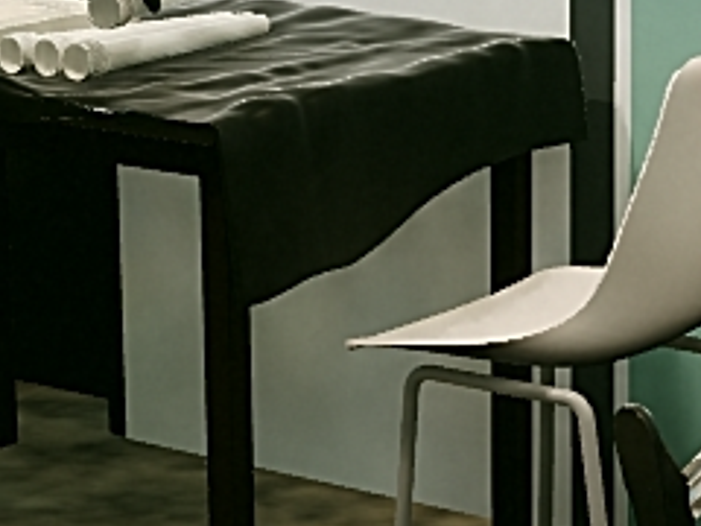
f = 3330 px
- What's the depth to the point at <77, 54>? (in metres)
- 4.36 metres
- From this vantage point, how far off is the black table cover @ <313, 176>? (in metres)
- 4.15 metres
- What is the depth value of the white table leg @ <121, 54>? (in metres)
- 4.37 metres
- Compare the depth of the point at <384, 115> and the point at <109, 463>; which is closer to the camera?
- the point at <384, 115>
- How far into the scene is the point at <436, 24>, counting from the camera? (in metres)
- 4.65 metres
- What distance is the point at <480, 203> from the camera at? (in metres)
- 4.83 metres
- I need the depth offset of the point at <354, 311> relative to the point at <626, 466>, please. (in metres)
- 1.14 metres
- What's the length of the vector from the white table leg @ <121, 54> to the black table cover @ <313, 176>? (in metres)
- 0.37 metres
